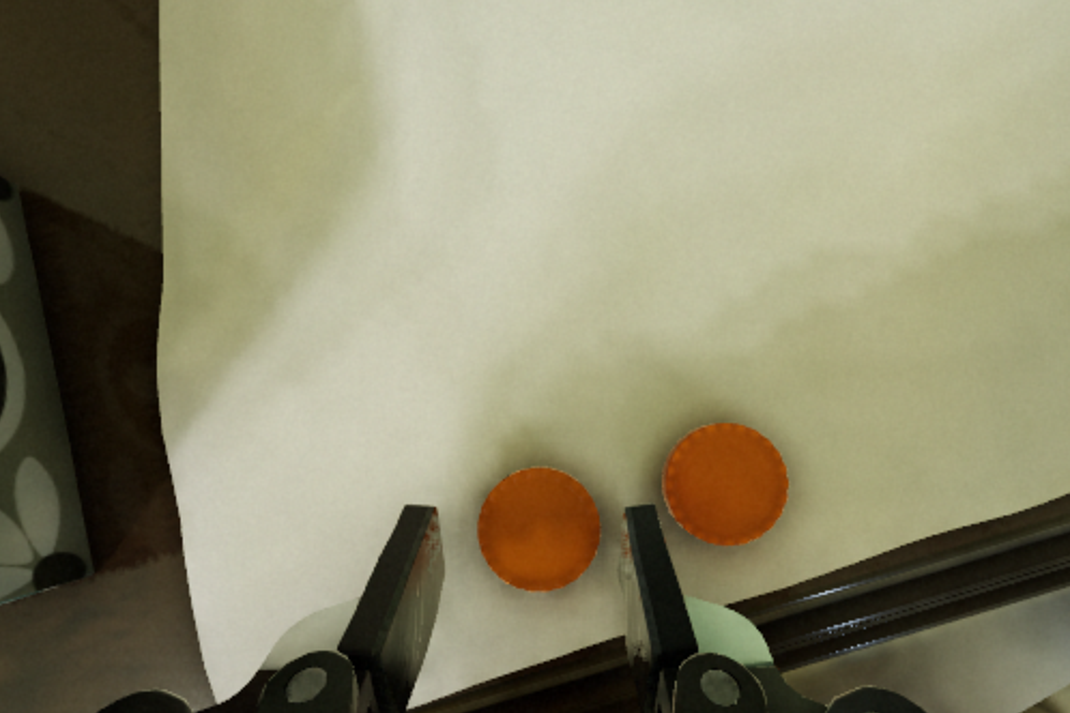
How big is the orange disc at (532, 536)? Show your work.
Actual size: about 3.2 cm
Edge pixels: (496, 573), (584, 485)
Apparent size = sqrt((584 - 496)^2 + (573 - 485)^2) = 124 px
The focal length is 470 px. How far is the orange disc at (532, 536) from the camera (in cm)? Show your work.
Depth = focal length * actual size / apparent size = 470 * 3.2 / 124 = 12.1 cm
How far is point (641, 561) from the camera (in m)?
0.09
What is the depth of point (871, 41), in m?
0.13
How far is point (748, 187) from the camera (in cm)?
13.1
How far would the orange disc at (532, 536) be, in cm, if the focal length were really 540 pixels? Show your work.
Depth = focal length * actual size / apparent size = 540 * 3.2 / 124 = 13.9 cm
